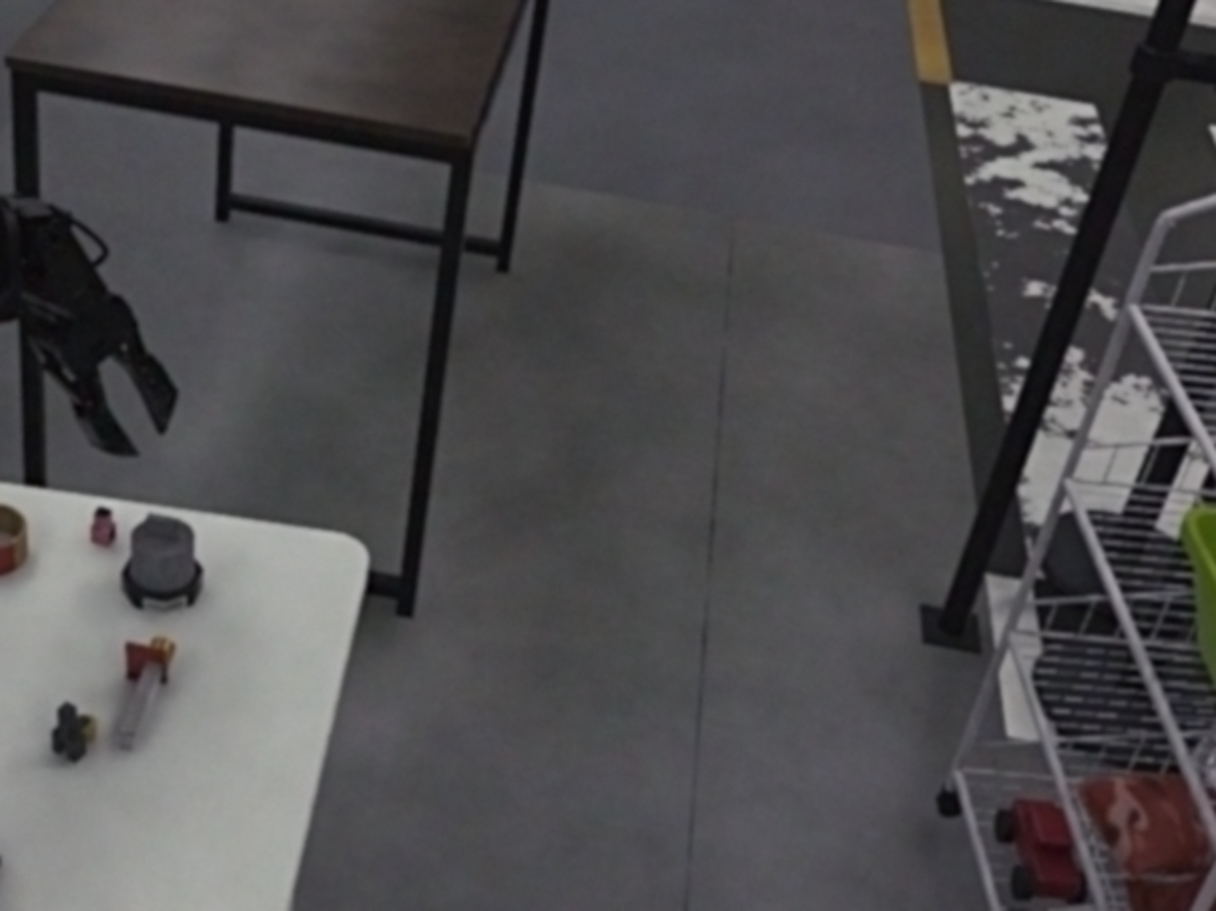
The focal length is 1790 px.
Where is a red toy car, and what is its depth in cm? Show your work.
Pixel: (1034, 829)
Edge pixels: (1023, 798), (1052, 898)
Size in the image = √((1052 - 1023)² + (898 - 798)²) = 104 px
Actual size ≈ 14.8 cm
Depth = focal length × actual size / size in the image = 1790 × 14.8 / 104 = 254.7 cm
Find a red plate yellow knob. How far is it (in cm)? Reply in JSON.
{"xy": [151, 665], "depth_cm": 158.4}
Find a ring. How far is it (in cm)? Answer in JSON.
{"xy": [1, 514], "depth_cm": 174.2}
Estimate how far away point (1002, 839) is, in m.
2.457
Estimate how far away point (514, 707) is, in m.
2.768
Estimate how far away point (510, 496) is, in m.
3.207
